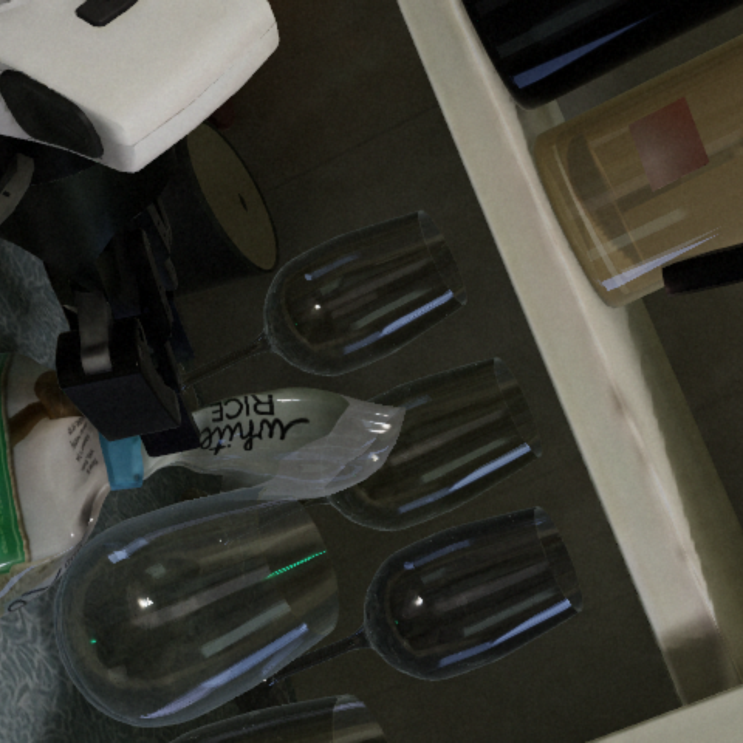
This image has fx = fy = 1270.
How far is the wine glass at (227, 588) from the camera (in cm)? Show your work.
Actual span ≈ 12.7 cm
Endpoints: (63, 663), (324, 544)
Span in the image = sqrt((324 - 63)^2 + (663 - 544)^2) = 287 px
Distance from the camera = focal length * actual span / span in the image = 1270 * 12.7 / 287 = 56.2 cm
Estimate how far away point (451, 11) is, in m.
0.46
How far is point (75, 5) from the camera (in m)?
0.34
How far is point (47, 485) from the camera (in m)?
0.52
